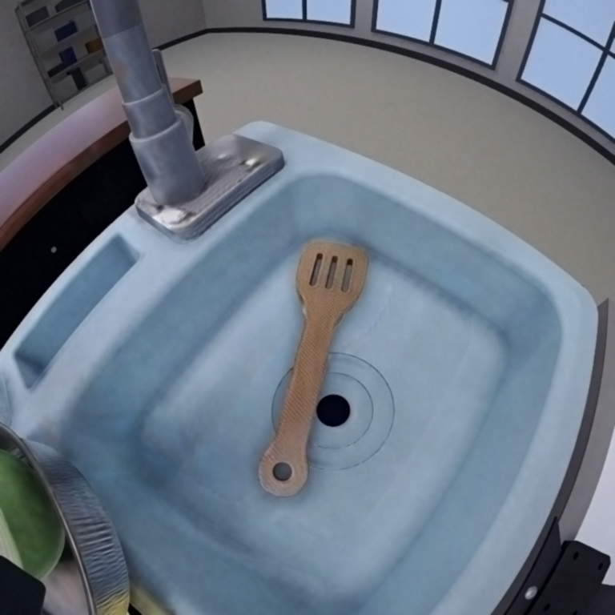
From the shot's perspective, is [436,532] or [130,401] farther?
[130,401]

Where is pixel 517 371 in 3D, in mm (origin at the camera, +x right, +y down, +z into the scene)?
(118, 36, 140)

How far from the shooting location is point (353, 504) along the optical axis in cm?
13.2

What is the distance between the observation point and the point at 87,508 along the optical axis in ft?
0.213

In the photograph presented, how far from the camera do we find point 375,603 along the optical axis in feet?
0.303

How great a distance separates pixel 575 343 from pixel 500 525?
0.094 m

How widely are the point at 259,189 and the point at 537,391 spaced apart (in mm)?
176

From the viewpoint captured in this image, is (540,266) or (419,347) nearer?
(540,266)

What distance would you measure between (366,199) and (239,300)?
0.321 feet

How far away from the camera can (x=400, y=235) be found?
17.2 cm

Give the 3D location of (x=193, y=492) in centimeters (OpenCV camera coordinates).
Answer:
(-6.0, 9.8, 13.3)

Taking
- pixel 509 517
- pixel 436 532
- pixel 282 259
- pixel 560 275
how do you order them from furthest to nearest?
pixel 282 259, pixel 560 275, pixel 436 532, pixel 509 517

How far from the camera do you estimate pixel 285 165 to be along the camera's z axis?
16.5cm

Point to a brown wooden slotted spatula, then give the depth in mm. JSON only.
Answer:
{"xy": [305, 375], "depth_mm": 159}

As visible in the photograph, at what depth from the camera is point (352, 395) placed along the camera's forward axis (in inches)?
6.44

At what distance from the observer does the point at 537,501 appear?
0.079 meters

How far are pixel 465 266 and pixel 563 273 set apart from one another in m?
0.062

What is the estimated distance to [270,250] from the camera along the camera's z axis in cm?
18.6
